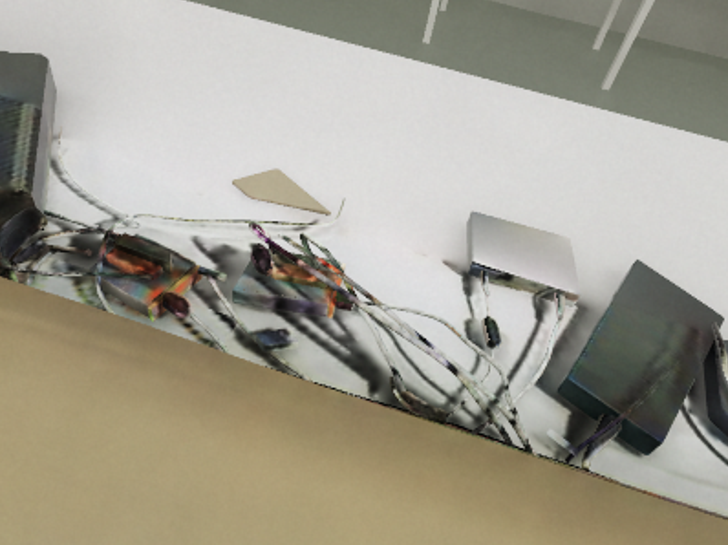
<question>Tell me if the flat grey box at (503, 258) would slide into a 8 cm opening without touching the sides.</question>
<answer>no</answer>
<question>Which object lies further away from the lens, the electronic module at (134, 253) or the flat grey box at (503, 258)?</question>
<answer>flat grey box</answer>
<question>How far is the big adapter at (648, 331) from where the picture was taken (cm)? Number only.</question>
<answer>50.5</answer>
